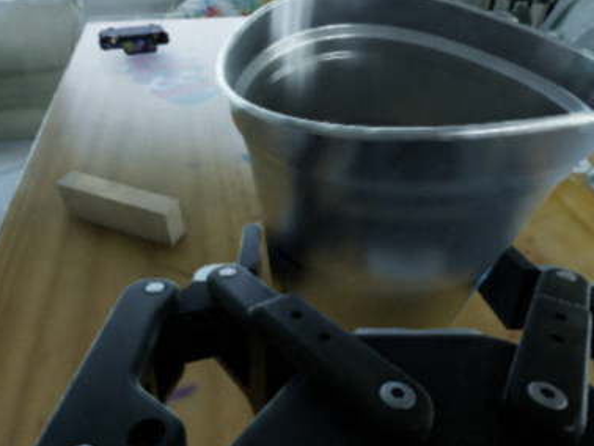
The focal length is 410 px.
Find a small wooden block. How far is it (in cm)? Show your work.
Position in the image: (151, 217)
Edge pixels: (56, 186), (183, 226)
Span in the image = √((183 − 56)² + (226 − 186)²) = 133 px
Actual span ≈ 7.8 cm
Depth = focal length × actual span ÷ span in the image = 410 × 7.8 ÷ 133 = 24.0 cm
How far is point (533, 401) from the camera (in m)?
0.068
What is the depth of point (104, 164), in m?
0.300
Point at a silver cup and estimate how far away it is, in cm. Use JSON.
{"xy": [409, 168], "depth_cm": 7.0}
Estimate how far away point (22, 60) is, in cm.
136.4
